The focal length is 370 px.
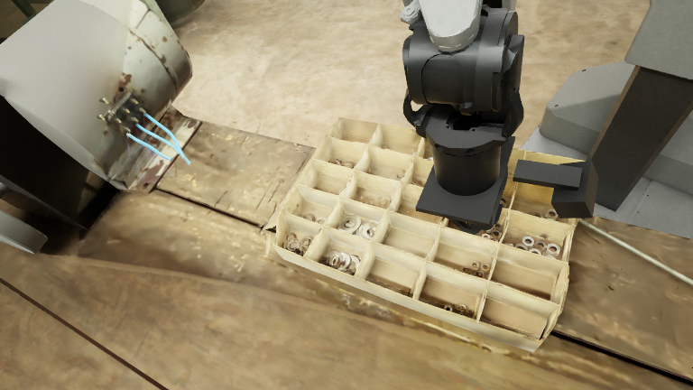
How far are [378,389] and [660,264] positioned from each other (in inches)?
12.24

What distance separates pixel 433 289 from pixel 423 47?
0.266m

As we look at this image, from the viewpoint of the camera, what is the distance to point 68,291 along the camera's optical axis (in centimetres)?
50.8

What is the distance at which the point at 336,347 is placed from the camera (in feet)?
1.301

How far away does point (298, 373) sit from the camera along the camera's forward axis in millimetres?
389

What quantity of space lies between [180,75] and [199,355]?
17.59 inches

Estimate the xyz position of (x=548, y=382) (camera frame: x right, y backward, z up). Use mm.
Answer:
(186, -342, -173)

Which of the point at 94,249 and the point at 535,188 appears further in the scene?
the point at 94,249

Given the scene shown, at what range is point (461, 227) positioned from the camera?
1.343 feet

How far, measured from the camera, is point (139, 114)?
55.5 cm

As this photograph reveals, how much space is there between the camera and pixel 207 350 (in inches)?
16.62

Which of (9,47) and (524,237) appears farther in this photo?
(9,47)

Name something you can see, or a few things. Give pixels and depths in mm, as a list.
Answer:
- beige parts tray (414, 251): 436 mm
- long thin rod (627, 246): 389 mm

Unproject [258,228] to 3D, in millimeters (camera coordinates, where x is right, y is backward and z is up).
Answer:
(-120, -503, -46)

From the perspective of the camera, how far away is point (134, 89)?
1.783ft

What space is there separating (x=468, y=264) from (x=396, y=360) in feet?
0.431

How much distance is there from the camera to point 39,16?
51.2 centimetres

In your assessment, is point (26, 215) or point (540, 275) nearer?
point (540, 275)
